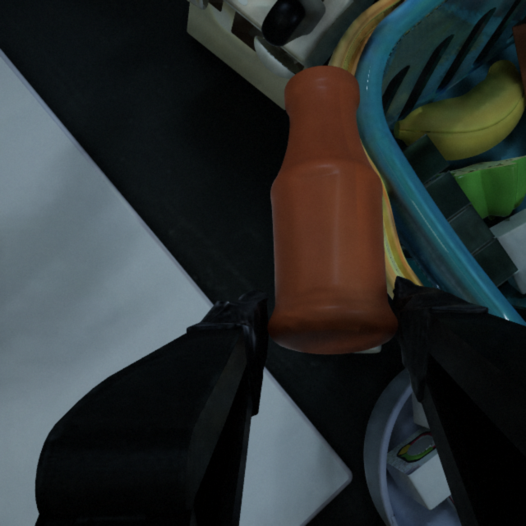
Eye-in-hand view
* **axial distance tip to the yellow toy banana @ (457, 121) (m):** 0.20
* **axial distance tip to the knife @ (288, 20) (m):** 0.08
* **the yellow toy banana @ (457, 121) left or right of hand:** right
